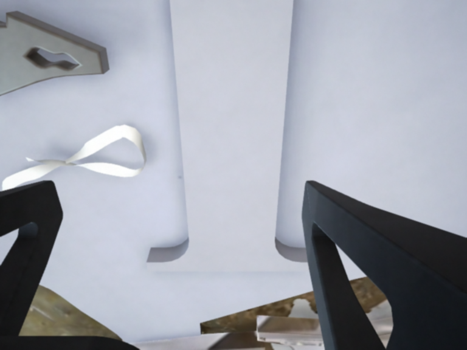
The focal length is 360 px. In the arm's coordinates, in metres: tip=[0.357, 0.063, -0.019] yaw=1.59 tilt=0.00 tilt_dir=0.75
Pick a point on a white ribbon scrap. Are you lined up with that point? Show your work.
White ribbon scrap: pixel (133, 134)
Where the gripper would land: (199, 114)
Offset right in the picture ≈ -0.038 m
Offset up in the picture ≈ -0.016 m
Picture right, in the arm's axes = (cos(yaw), sin(yaw)) = (cos(1.59), sin(1.59)) = (-0.019, 1.000)
Picture up, in the arm's axes = (-sin(yaw), cos(yaw)) = (-1.000, -0.019)
Move = offset right · picture right + offset up · picture up = -0.038 · (-0.019, 1.000) + (-0.016) · (-1.000, -0.019) = (0.017, -0.038) m
Goal = tip + move = (0.357, 0.063) + (0.017, -0.038) = (0.374, 0.025) m
Length of the move = √(0.017² + (-0.038)²) = 0.042 m
Lined up (within 0.02 m)? 0.042 ≥ 0.02, so no
